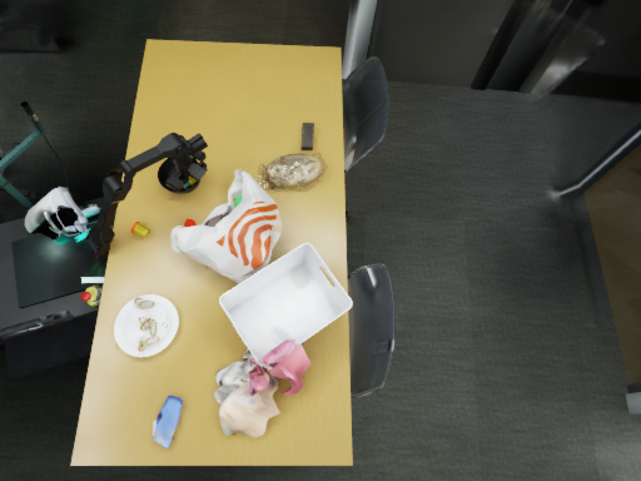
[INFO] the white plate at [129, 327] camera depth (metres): 1.70
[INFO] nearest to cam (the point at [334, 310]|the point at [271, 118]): point at [334, 310]
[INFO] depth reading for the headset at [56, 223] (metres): 1.80
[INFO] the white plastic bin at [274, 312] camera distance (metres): 1.75
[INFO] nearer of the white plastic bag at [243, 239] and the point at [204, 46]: white plastic bag at [243, 239]
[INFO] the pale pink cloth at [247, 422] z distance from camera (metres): 1.56
